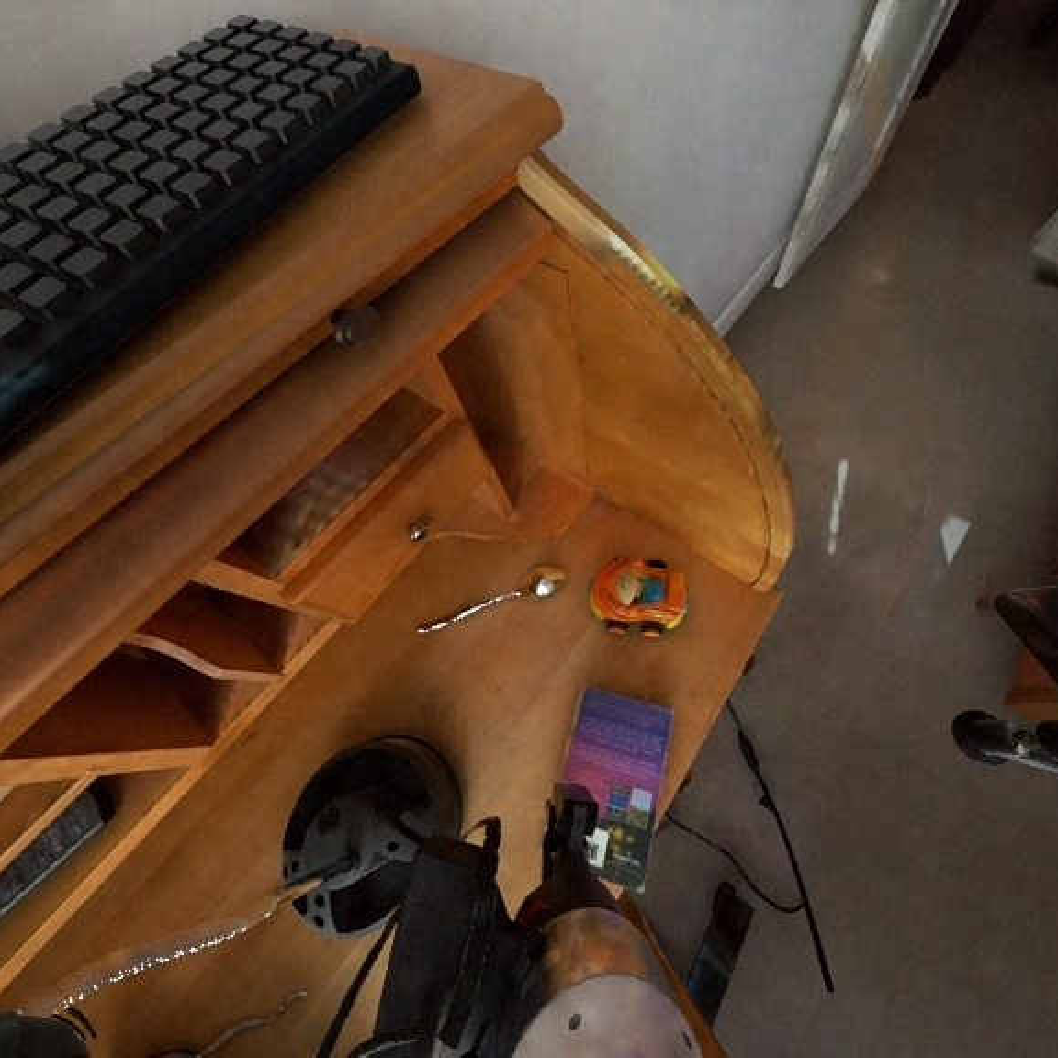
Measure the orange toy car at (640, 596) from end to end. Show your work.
True size: about 11.6 cm
Edges: (589, 593), (686, 599)
Size in pixels = sqrt((686 - 589)^2 + (599 - 593)^2) = 97 px
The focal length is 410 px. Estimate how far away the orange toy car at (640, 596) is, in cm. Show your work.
Distance = focal length * true size / size in pixels = 410 * 11.6 / 97 = 49.0 cm
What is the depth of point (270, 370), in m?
0.210
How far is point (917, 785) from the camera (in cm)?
103.1
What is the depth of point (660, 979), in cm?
18.4
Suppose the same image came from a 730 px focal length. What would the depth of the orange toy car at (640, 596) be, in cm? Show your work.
Distance = focal length * true size / size in pixels = 730 * 11.6 / 97 = 87.3 cm
